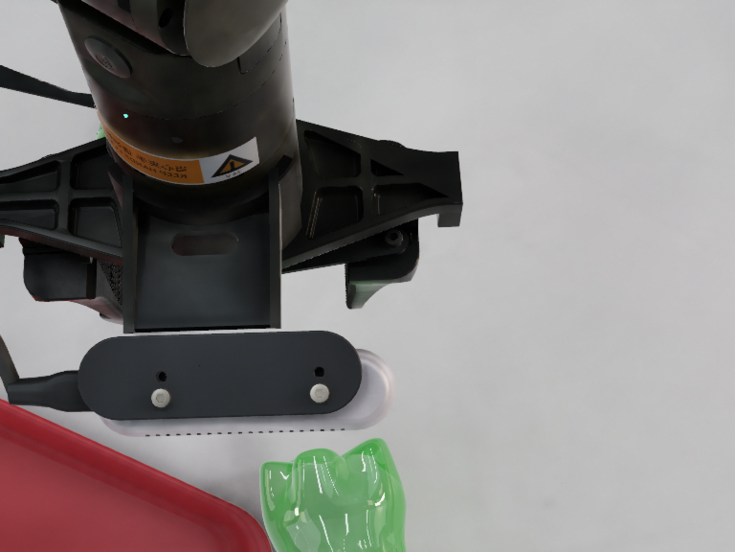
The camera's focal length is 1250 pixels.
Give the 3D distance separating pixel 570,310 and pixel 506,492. around 92 millimeters
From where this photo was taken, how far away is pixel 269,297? around 362 millimeters
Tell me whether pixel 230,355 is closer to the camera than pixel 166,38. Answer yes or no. no
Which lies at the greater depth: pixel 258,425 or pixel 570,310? pixel 570,310
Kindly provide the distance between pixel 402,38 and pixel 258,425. around 317 millimeters
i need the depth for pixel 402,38 around 629 millimeters
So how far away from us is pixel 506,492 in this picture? around 587 millimeters
